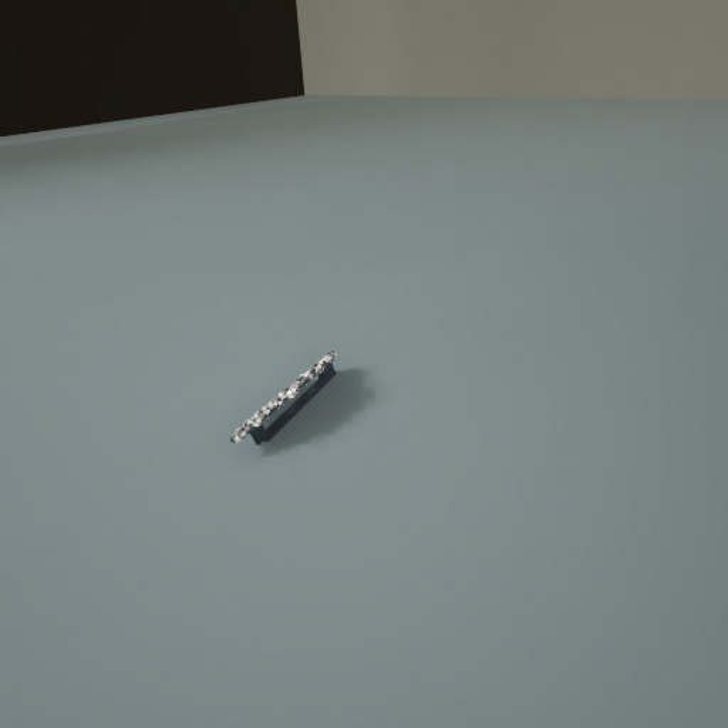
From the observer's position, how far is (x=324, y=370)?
13.9 cm

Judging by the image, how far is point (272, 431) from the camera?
0.12 m

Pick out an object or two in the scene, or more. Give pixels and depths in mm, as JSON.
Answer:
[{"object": "silver rhinestone hair pin", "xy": [259, 431], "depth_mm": 119}]

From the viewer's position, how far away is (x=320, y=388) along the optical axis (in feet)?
0.45

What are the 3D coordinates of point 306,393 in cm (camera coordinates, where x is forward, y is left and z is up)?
(13.6, 1.7, -0.9)

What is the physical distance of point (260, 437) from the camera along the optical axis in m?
0.12

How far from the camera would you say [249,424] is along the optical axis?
0.375 ft

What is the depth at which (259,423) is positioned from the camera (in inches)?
4.54

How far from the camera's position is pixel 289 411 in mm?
129

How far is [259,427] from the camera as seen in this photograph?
0.392 ft
